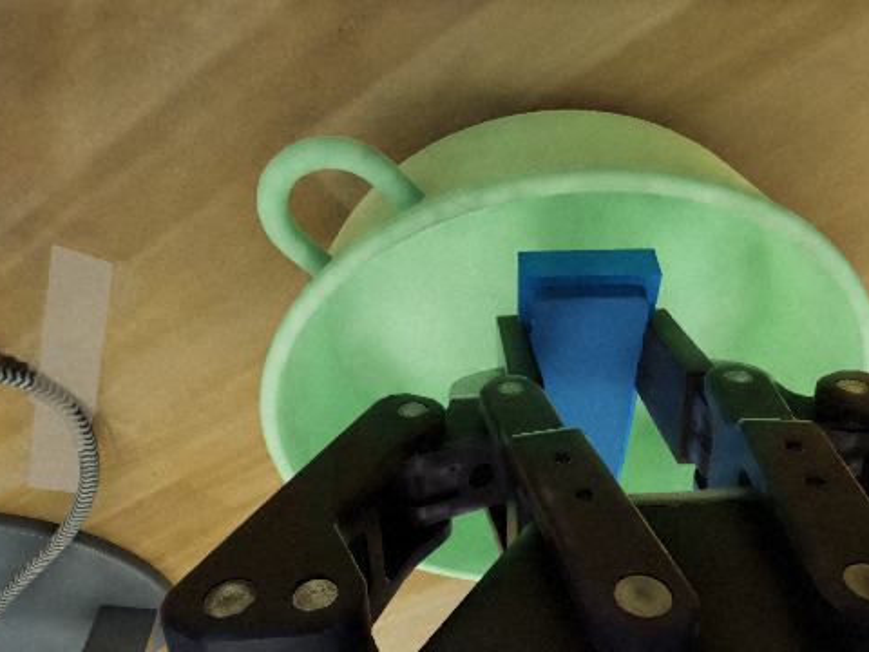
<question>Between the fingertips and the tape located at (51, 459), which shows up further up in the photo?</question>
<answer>the fingertips</answer>
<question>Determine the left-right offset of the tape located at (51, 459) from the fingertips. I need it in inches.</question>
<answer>left 7.4 inches</answer>
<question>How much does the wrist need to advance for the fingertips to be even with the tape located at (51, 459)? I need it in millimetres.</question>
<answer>74 millimetres</answer>
